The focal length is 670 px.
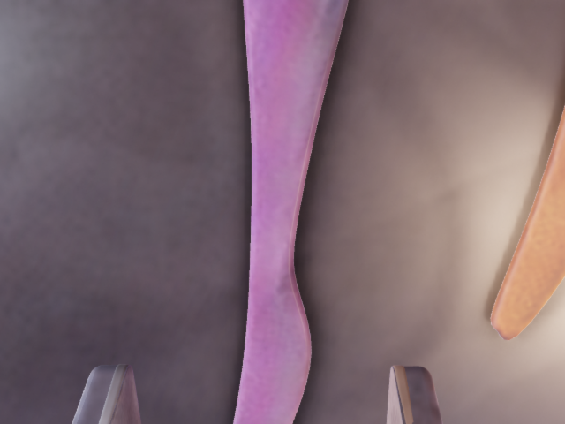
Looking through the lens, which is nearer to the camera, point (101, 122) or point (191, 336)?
point (101, 122)

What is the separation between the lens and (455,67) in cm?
17.8

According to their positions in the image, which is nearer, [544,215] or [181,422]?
[544,215]

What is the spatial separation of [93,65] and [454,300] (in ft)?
0.400

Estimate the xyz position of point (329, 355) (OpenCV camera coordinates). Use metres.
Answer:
(0.014, 0.044, 0.206)

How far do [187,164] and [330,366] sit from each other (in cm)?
7.6

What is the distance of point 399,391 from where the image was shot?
107 millimetres

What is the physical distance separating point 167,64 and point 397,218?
3.01 inches

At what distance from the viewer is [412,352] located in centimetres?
20.6

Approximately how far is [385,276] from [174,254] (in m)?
0.062

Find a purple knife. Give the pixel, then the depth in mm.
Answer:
[278, 101], 175 mm

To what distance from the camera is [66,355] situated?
0.204m

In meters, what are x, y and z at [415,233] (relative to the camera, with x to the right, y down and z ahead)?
(0.038, 0.006, 0.193)

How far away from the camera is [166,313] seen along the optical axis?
0.657 ft

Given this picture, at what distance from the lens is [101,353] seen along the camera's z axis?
204 mm

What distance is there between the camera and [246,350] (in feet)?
0.653

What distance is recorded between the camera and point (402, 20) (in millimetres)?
174

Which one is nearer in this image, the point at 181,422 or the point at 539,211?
the point at 539,211
